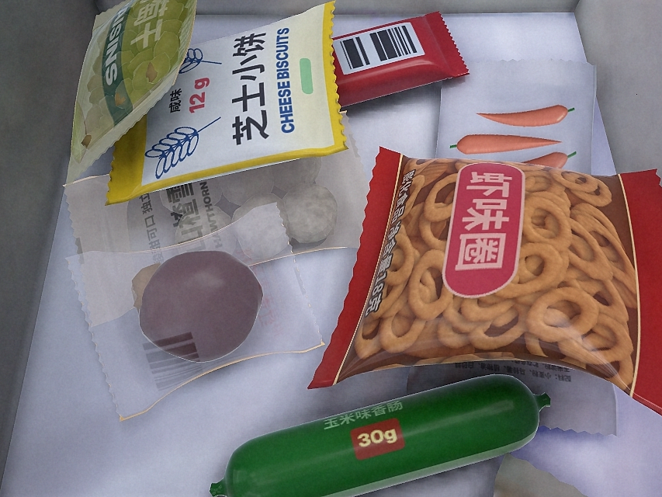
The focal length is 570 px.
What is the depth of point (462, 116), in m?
0.205
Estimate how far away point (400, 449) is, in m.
0.145
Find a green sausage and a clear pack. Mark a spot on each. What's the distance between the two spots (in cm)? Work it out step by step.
Green sausage: at (367, 452), depth ≈ 14.5 cm
Clear pack: at (151, 321), depth ≈ 15.4 cm
Gap in the image plane ≈ 6.6 cm
Depth gap = 15.4 - 14.5 = 0.9 cm
Total distance = √(gap in the image plane² + depth gap²) = √(6.6² + 0.9²) = 6.7 cm
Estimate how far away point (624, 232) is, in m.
0.144
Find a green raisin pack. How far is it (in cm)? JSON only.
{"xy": [125, 92], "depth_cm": 16.0}
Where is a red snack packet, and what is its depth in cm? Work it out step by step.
Pixel: (409, 43)
Opposite edges: (387, 24), (404, 90)
Size in the image = √((404 - 387)² + (90 - 24)²) = 68 px
Physical size ≈ 2.6 cm
Depth = focal length · physical size / size in the image = 570 · 2.6 / 68 = 21.8 cm
